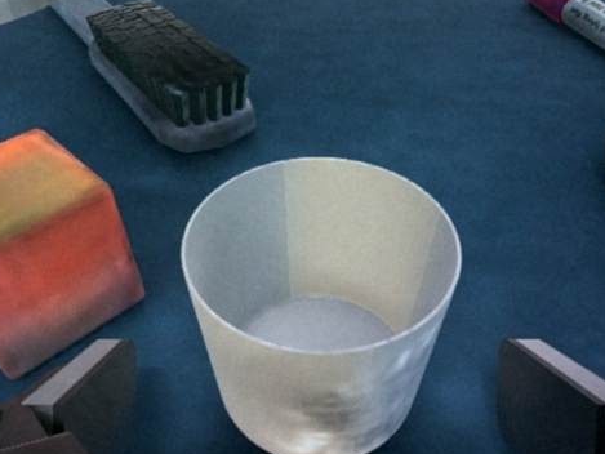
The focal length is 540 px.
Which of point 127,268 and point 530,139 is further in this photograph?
point 530,139

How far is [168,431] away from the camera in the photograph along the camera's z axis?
0.411 ft

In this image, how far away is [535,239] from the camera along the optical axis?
0.172 metres

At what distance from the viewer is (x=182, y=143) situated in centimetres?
20.2

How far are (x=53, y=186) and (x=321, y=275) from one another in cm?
7.1

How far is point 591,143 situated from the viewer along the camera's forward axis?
210 millimetres

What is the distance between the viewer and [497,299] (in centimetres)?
15.4

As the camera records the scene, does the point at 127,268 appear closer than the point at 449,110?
Yes

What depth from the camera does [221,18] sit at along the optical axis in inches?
11.93

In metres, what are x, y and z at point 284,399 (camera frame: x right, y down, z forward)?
(-0.003, 0.031, 0.098)

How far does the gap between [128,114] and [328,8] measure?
14.4 cm

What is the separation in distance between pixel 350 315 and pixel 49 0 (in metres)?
0.104

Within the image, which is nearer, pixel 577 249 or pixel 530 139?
pixel 577 249

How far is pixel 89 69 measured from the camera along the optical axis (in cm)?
26.0

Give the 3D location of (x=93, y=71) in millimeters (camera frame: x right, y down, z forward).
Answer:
(-100, -74, 258)

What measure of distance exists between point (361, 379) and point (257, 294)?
0.185 feet

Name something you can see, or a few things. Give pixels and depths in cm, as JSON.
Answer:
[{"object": "orange cube", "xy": [34, 203], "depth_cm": 12.1}, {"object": "white round container", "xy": [270, 262], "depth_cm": 14.1}]

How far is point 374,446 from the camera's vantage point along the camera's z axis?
0.119m
